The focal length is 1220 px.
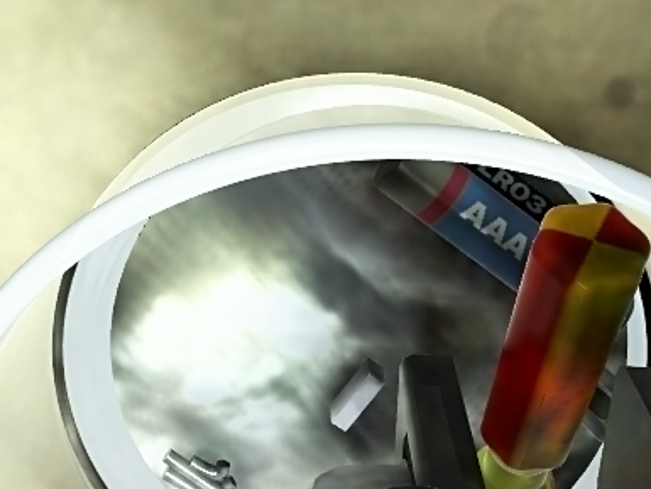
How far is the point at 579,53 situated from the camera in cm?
19.0

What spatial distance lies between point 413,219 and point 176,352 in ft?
0.147

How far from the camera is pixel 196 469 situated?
0.205m

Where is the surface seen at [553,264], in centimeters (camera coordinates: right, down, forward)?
(2.3, 0.2, 12.6)

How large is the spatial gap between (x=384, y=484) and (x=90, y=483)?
9.1 centimetres

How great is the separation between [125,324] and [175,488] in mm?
32

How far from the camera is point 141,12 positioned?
0.614 ft

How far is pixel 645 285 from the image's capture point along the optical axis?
19.8cm

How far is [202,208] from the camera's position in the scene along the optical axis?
0.632ft

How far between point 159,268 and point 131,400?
2.4cm

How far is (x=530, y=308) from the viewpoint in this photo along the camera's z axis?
0.437 feet

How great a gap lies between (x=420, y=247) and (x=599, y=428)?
1.65 inches

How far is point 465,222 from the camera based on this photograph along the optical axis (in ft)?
0.600

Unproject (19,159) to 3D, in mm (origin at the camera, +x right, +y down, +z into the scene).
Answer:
(-50, -14, 195)

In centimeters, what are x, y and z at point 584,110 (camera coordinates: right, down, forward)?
(4.0, -2.1, 19.3)

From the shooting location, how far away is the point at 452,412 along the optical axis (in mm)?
147

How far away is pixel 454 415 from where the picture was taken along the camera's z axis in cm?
14.7
